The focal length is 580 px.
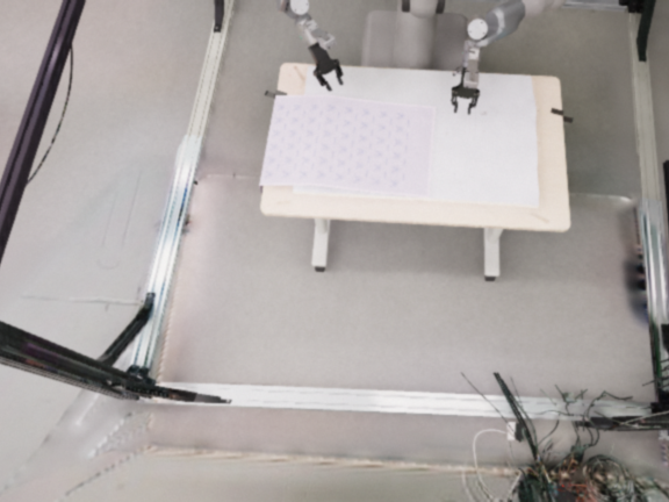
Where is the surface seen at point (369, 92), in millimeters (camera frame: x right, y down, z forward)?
(125, -552, 2020)

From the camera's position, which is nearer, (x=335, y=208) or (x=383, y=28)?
(x=335, y=208)

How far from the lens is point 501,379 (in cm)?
219.3

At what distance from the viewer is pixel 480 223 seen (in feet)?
6.02

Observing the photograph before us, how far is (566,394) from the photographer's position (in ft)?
7.03

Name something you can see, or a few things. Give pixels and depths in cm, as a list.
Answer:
- lilac towel [301, 123]: 198.1 cm

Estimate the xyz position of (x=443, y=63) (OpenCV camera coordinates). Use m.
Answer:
(0.472, -0.815, 2.499)

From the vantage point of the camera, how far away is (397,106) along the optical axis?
198.8 centimetres

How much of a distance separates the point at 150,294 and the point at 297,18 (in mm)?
1264

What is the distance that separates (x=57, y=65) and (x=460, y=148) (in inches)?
48.19

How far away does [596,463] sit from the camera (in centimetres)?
209.0

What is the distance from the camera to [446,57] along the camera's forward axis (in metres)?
2.51

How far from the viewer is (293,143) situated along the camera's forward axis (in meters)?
1.96

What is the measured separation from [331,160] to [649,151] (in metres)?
1.60

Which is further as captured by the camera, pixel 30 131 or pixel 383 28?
pixel 383 28

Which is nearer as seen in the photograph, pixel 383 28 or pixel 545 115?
pixel 545 115

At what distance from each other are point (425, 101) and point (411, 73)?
0.415ft

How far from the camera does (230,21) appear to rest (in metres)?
2.98
